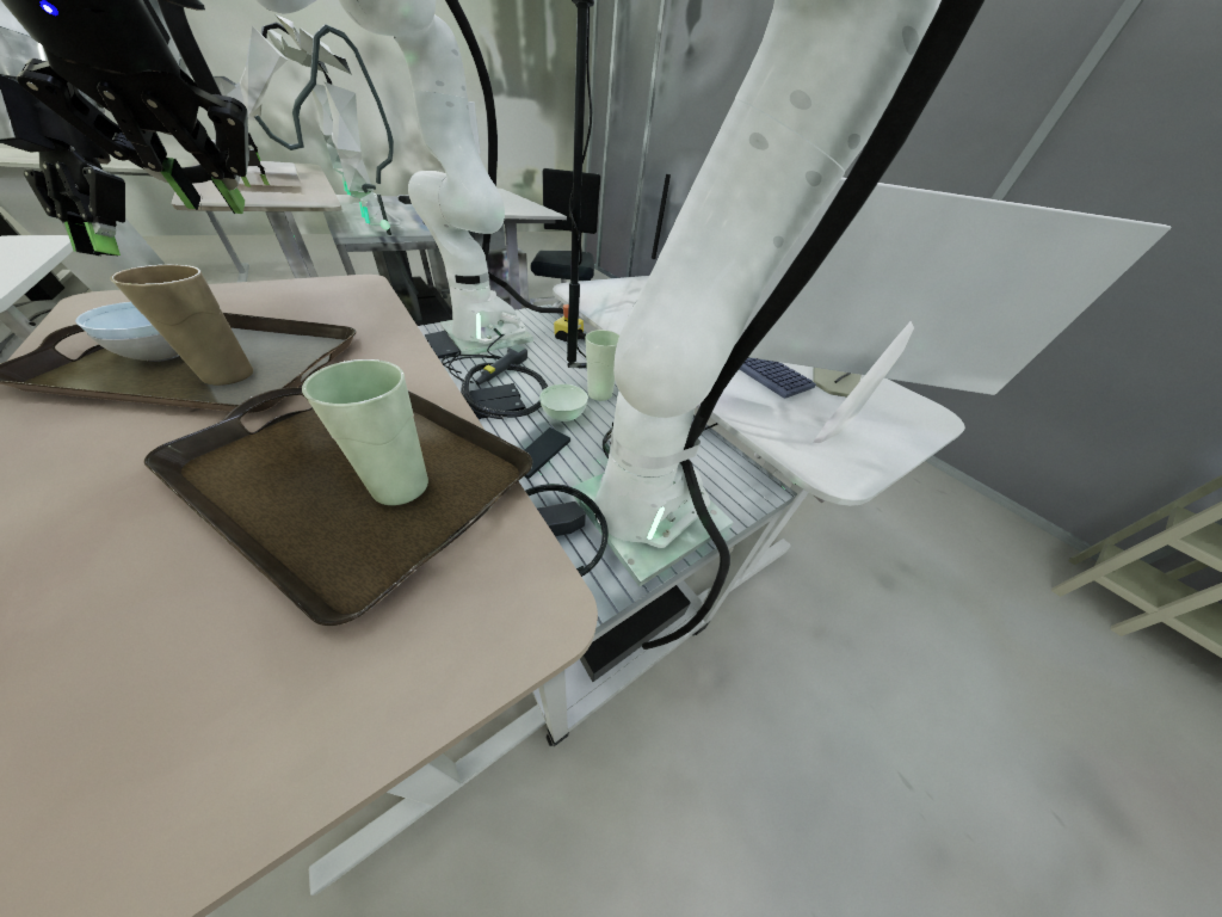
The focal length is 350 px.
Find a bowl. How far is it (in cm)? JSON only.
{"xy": [149, 348], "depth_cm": 57.5}
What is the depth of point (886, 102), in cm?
25.2
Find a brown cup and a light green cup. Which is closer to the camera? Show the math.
Brown cup: pixel (195, 320), depth ≈ 51.5 cm
Light green cup: pixel (349, 398), depth ≈ 39.9 cm
Depths: 39.9 < 51.5
Closer: light green cup
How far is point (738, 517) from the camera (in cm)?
68.7
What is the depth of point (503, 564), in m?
0.407
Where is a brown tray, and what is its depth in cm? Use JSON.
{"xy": [321, 508], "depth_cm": 43.2}
